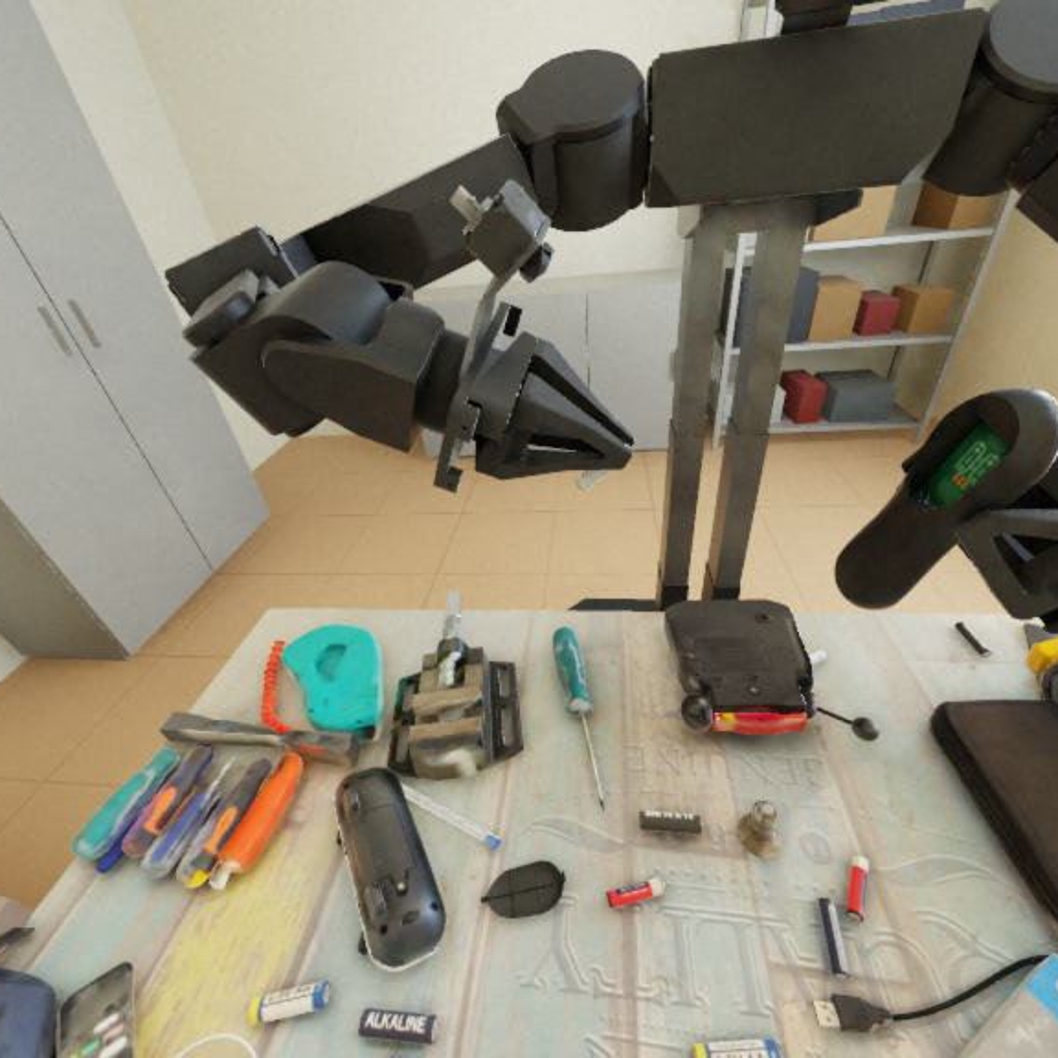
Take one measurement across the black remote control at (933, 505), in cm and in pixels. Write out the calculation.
Real size ≈ 13.5 cm
Endpoints: (843, 596), (1046, 393)
Size in pixels = √((1046 − 843)² + (596 − 393)²) = 287 px
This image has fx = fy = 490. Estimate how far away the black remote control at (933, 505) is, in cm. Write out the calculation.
Distance from the camera = focal length × real size ÷ size in pixels = 490 × 13.5 ÷ 287 = 23.0 cm
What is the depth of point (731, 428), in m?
0.785
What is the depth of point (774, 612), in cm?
54.0
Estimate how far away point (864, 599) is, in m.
0.282
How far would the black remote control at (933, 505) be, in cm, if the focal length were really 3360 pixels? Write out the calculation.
Distance from the camera = focal length × real size ÷ size in pixels = 3360 × 13.5 ÷ 287 = 158.0 cm
